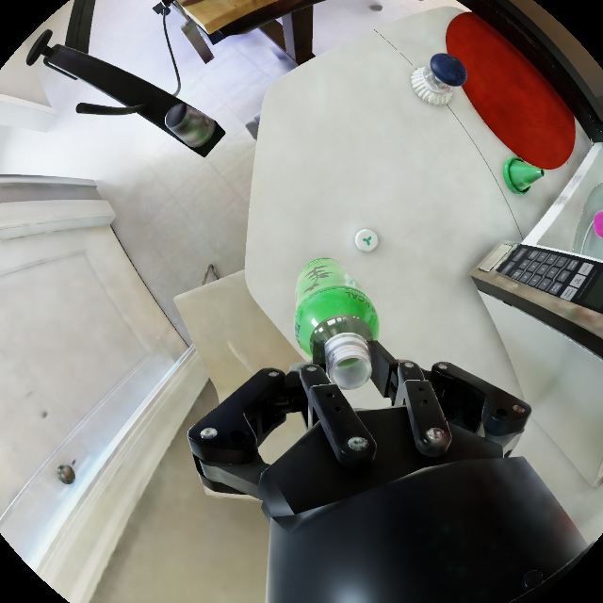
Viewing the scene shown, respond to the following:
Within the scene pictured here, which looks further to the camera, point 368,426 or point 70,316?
point 70,316

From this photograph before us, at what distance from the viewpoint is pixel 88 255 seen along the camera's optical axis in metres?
0.831

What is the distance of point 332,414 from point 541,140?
60.7 cm

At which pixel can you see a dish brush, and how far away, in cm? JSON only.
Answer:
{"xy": [440, 89], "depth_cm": 25.5}

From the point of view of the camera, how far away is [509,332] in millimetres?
324

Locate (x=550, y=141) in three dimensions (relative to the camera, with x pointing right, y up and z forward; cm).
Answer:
(49.9, 31.9, 28.0)

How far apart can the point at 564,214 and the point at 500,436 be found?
0.481 m

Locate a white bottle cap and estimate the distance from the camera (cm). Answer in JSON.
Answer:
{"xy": [363, 236], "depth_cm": 34.9}

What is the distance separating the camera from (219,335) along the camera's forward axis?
691mm

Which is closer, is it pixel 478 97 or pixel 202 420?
pixel 202 420

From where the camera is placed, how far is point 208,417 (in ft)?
0.274

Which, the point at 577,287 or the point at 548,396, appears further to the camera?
the point at 548,396

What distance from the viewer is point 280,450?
0.535 metres

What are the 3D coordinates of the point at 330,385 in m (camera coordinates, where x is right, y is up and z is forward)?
(0.011, -0.033, 0.100)

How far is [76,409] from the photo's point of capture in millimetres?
529

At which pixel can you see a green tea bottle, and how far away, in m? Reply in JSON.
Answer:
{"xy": [351, 325], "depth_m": 0.167}

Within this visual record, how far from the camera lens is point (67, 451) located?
1.370ft

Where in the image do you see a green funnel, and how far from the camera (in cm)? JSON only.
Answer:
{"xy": [518, 173], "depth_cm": 29.1}

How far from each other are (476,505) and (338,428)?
53mm

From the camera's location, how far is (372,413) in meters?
0.091

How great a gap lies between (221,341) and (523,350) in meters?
0.692
